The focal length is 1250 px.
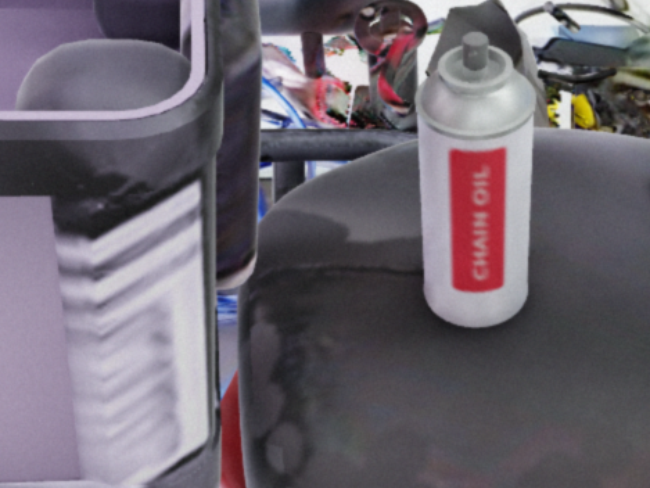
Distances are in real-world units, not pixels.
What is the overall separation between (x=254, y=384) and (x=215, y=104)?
0.917 ft

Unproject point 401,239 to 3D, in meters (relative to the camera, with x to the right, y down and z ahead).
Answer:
(0.040, -0.003, 0.657)

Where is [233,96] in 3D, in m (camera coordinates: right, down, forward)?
(-0.033, -0.054, 0.457)

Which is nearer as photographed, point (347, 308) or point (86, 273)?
point (86, 273)

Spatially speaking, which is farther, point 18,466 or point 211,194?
point 18,466

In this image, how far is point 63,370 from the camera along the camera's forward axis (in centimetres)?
42.2

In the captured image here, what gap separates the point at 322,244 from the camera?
670 mm

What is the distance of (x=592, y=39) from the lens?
2.243m

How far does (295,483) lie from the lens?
1.945 ft

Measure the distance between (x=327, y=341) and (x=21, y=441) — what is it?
0.207 m

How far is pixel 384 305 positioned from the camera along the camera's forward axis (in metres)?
0.624

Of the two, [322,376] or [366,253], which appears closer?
[322,376]

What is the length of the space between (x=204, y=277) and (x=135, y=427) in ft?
0.216

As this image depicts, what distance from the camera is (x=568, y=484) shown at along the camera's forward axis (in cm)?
55.7

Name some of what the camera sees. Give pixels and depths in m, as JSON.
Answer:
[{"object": "spray can", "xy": [474, 291], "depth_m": 0.588}]

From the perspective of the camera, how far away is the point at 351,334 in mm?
617

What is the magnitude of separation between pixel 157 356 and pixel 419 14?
1.674 m

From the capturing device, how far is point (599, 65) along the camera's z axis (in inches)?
84.40
